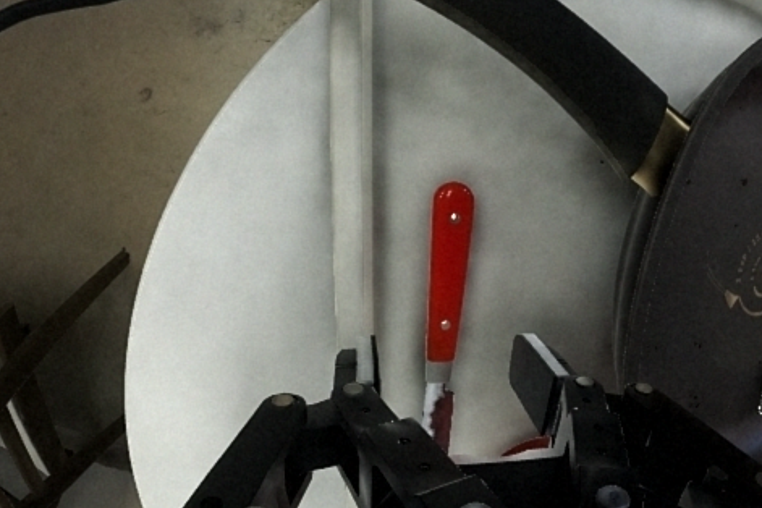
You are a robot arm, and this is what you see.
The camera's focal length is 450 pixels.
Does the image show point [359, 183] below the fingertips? No.
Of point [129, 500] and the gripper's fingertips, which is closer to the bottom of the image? Point [129, 500].
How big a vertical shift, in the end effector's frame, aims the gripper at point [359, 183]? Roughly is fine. 6 cm up.
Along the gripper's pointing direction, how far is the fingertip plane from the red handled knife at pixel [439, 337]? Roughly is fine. About 4 cm.
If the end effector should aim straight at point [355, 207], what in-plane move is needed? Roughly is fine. 3 cm to the left and 5 cm up.
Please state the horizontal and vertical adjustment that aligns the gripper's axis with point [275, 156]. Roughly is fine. 7 cm to the left and 7 cm up.
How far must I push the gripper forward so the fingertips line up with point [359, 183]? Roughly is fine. About 3 cm.
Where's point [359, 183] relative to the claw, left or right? Left.
